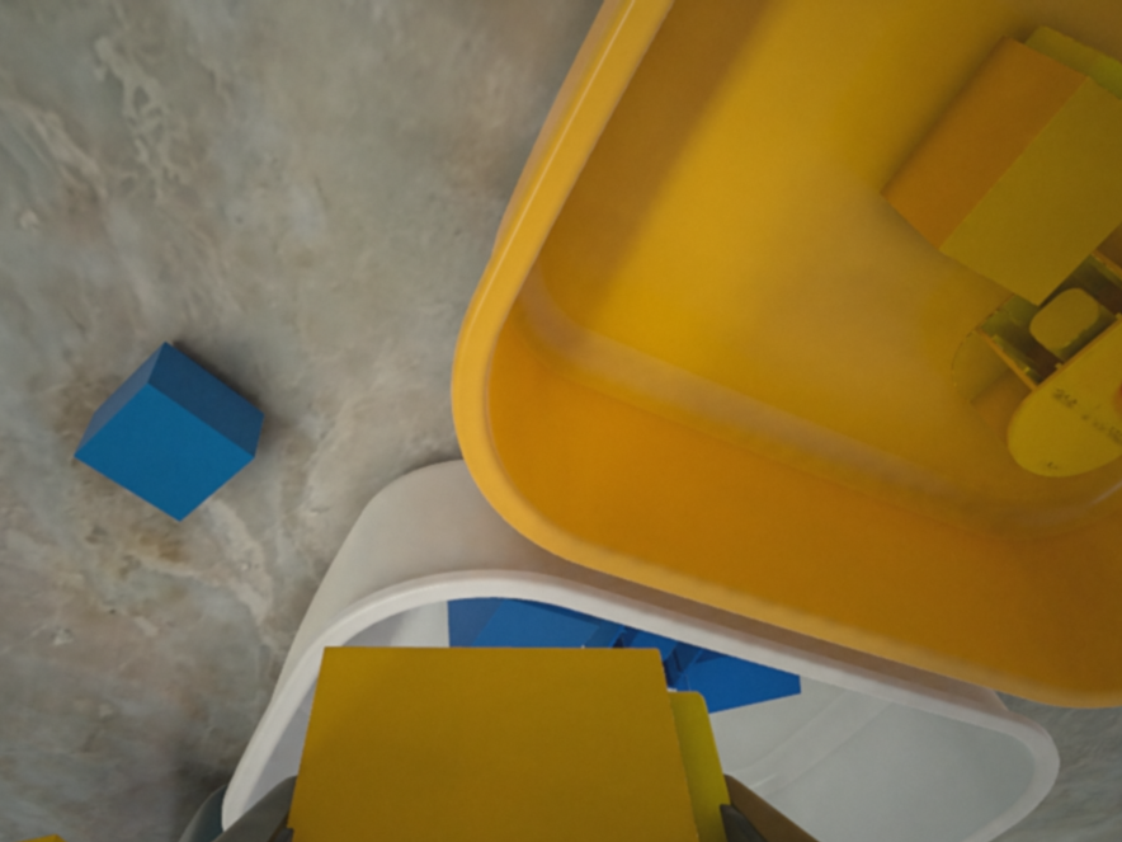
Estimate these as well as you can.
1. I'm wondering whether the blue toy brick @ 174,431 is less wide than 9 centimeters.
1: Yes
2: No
1
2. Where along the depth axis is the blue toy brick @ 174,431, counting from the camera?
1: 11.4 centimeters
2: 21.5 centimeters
2
